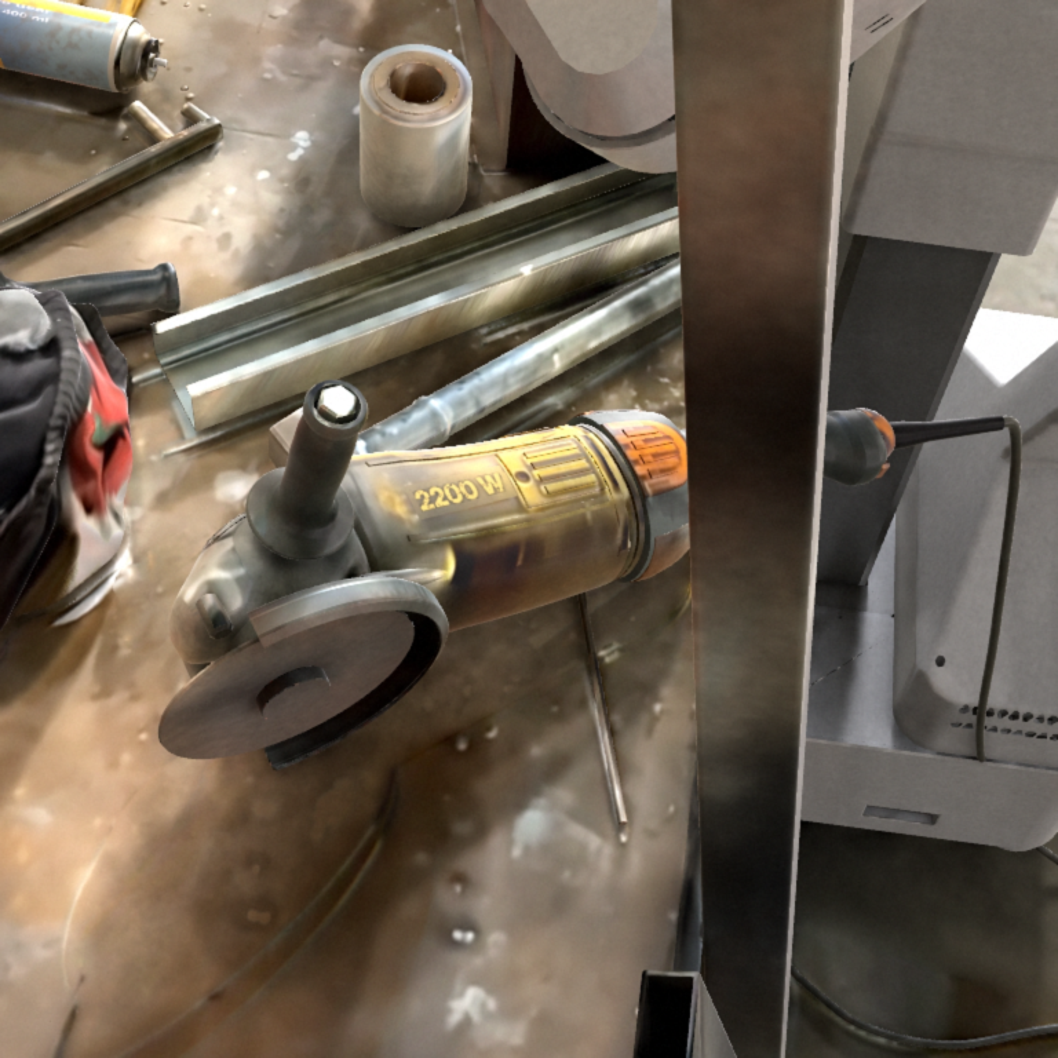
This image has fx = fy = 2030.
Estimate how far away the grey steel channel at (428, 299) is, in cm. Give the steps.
Real size ≈ 7.8 cm
Edges: (405, 234), (442, 339)
Size in pixels = √((442 − 405)² + (339 − 234)²) = 111 px
Depth = focal length × real size / size in pixels = 2030 × 7.8 / 111 = 142.6 cm
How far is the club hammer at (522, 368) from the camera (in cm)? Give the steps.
Real size ≈ 3.0 cm
Edges: (512, 349), (533, 388)
Size in pixels = √((533 − 512)² + (388 − 349)²) = 44 px
Depth = focal length × real size / size in pixels = 2030 × 3.0 / 44 = 138.4 cm
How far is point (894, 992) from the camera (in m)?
2.123
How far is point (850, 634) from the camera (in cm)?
206.8
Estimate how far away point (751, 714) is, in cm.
94.1
